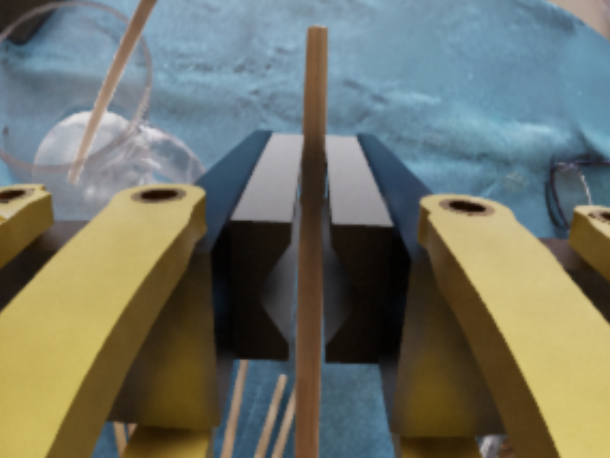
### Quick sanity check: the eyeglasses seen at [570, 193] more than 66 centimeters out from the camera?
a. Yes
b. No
b

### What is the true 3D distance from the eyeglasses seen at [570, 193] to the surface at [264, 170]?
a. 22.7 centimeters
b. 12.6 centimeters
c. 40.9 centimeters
c

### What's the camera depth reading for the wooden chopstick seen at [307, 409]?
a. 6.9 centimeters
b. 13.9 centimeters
b

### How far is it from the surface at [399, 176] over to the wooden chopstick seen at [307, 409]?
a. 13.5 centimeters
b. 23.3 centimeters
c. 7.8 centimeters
c

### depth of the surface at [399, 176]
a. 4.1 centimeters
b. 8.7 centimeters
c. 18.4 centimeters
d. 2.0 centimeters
b

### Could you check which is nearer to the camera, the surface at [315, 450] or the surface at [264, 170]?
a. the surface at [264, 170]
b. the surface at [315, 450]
a

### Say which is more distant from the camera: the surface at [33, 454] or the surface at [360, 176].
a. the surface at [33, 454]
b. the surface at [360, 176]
b

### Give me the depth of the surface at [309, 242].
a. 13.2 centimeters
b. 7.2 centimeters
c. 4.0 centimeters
a

